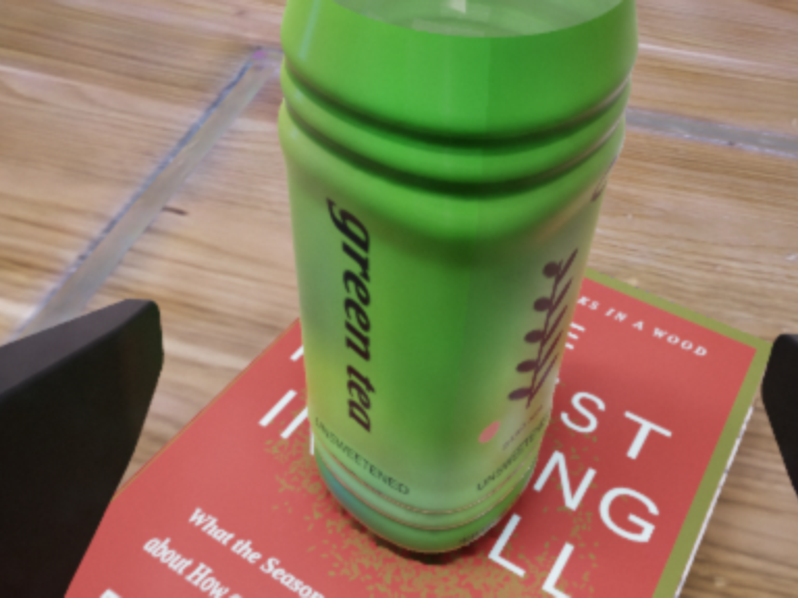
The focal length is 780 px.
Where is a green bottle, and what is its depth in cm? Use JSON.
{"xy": [481, 179], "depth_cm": 12.8}
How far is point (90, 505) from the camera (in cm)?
9.1
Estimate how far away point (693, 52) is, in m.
0.54
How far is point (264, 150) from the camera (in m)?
0.43
